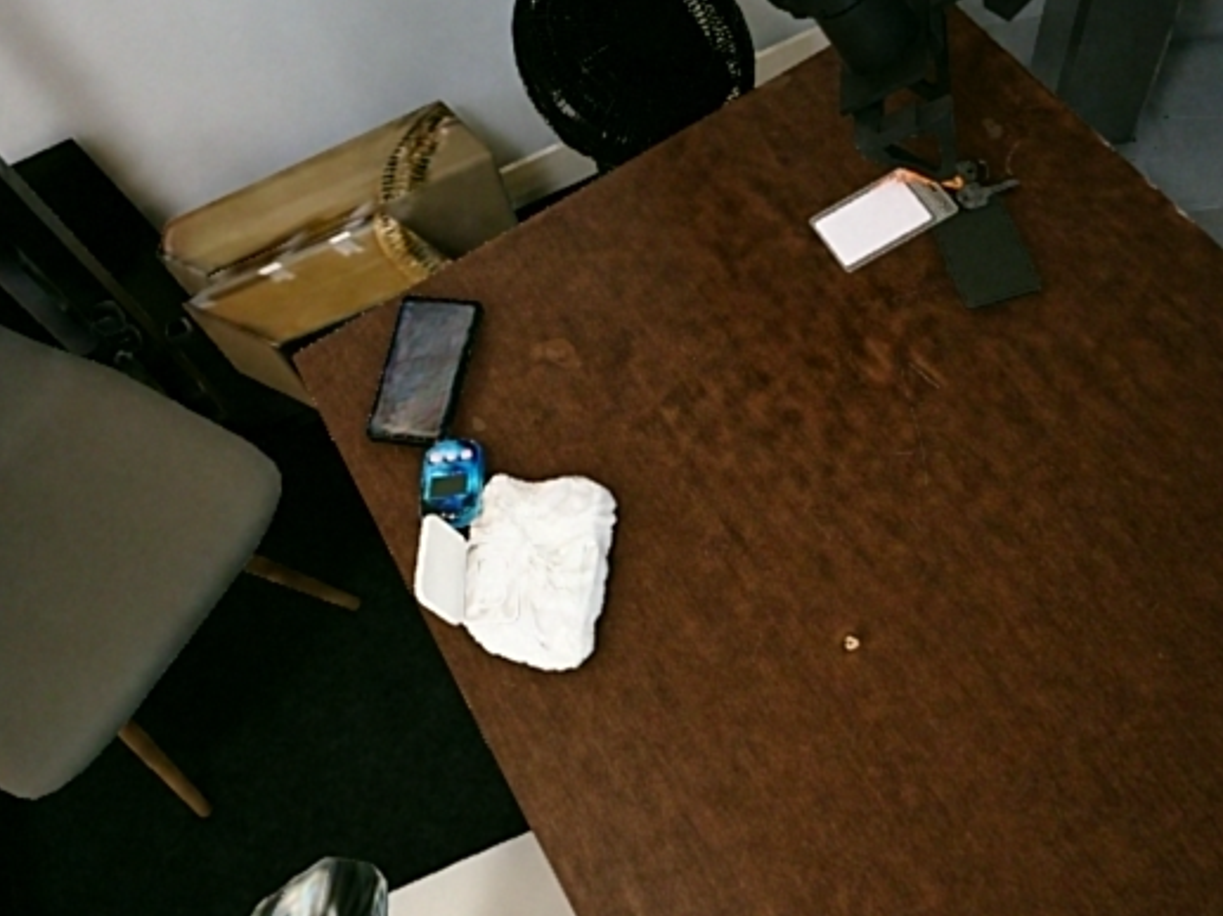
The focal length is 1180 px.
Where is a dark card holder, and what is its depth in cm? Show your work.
Location: (973, 235)
Edge pixels: (941, 253), (1019, 236)
Apparent span = √((1019 − 941)² + (253 − 236)²) = 80 px
True span ≈ 6.5 cm
Distance from the camera = focal length × true span ÷ apparent span = 1180 × 6.5 ÷ 80 = 95.9 cm
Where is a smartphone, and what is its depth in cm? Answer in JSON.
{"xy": [436, 391], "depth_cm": 104.2}
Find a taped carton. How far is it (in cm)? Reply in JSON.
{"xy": [320, 200], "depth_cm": 169.7}
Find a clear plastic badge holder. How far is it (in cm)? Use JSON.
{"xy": [862, 216], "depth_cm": 103.9}
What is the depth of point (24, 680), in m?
1.343
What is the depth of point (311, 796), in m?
1.700
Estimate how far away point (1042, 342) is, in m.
0.962
